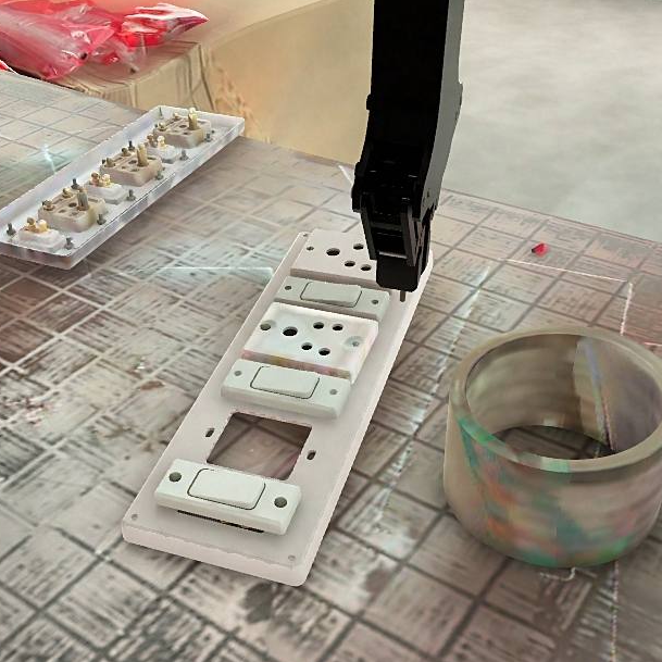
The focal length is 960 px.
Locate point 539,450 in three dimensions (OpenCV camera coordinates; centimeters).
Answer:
(9.4, 5.4, 44.1)

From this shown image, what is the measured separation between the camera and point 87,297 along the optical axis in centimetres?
55.0

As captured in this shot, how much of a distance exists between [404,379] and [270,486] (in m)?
0.117

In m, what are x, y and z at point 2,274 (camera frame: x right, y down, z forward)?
(-0.200, -0.034, 0.572)

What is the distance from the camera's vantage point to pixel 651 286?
0.555 meters

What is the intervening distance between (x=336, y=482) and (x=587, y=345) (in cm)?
12.4

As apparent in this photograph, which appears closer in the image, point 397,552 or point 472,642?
point 472,642

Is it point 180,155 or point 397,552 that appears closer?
point 397,552

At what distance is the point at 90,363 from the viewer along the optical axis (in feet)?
1.629

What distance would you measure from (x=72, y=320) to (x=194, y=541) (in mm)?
197

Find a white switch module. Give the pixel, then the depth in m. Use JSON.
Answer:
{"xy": [264, 385], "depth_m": 0.442}

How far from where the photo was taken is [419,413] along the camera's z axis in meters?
0.462

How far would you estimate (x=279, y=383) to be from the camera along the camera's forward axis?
0.441m

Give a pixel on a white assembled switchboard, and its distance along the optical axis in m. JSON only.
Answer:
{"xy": [169, 144], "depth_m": 0.708}

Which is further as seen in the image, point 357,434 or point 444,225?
point 444,225

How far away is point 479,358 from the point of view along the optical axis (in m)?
0.412

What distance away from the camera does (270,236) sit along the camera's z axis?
60.8cm

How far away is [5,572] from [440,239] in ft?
1.101

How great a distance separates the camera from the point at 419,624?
1.186 ft
